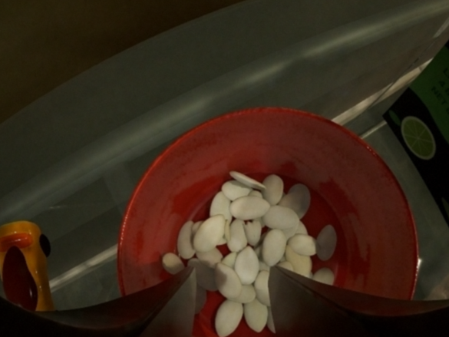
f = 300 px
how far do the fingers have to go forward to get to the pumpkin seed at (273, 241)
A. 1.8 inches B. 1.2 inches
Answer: B
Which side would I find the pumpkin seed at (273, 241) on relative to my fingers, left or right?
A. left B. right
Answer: B
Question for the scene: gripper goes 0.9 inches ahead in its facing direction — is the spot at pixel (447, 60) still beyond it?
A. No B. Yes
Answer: B
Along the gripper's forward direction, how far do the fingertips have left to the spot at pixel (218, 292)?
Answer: 0.6 inches
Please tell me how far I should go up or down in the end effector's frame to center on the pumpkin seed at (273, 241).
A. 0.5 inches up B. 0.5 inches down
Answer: B
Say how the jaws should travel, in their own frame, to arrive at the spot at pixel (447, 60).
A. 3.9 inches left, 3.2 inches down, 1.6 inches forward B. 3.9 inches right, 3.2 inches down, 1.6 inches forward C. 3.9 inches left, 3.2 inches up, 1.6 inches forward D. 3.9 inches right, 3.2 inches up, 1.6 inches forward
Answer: D
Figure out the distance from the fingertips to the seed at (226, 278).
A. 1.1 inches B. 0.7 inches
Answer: A
